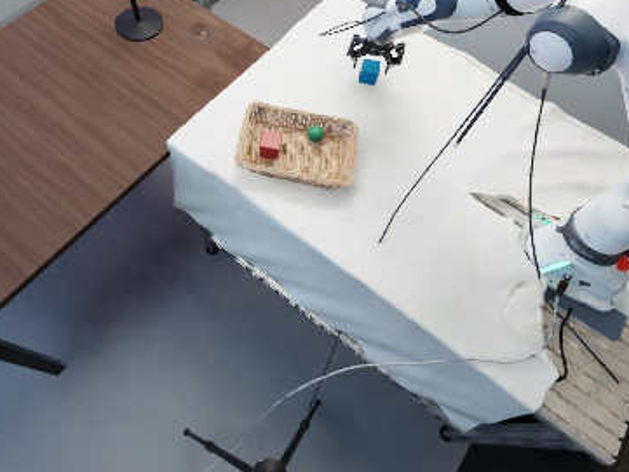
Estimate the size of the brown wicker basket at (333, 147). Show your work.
Real size ≈ 30.0 cm
Edges: (238, 134), (356, 158)
Apparent size = √((356 - 238)² + (158 - 134)²) = 120 px
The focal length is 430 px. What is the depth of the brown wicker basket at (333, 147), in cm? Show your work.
Depth = focal length × real size / apparent size = 430 × 30.0 / 120 = 107.5 cm
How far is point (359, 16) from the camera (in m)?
1.398
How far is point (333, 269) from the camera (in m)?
1.042
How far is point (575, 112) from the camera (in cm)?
185.0
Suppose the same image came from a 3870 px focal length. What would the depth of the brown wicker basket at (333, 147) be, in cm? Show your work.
Depth = focal length × real size / apparent size = 3870 × 30.0 / 120 = 967.5 cm
